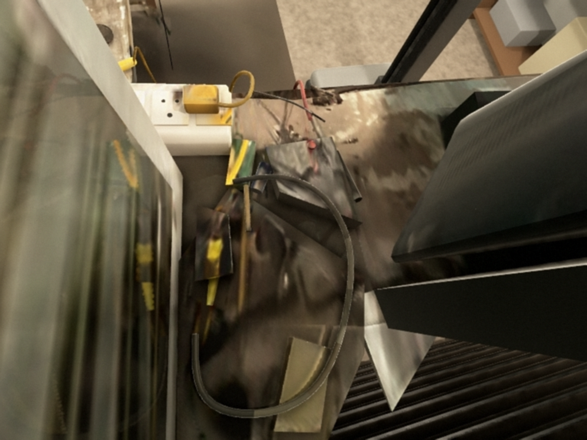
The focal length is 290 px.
Input: The dark rectangular block at column 215, row 247 is it farther from camera than point column 370, row 421? Write 1 for yes and 0 for no.
Output: 0
Input: Find the distance between point column 140, row 370 and the camera.
Output: 0.208 m
Input: From the dark rectangular block at column 215, row 247, how far is the yellow cable at column 244, row 101?
Output: 0.189 m
Input: How much farther than the yellow cable at column 244, row 101 is point column 303, row 124 from the camera?
Output: 0.060 m
Input: How much farther from the camera is point column 515, row 66 than point column 332, row 151?
Output: 1.446 m
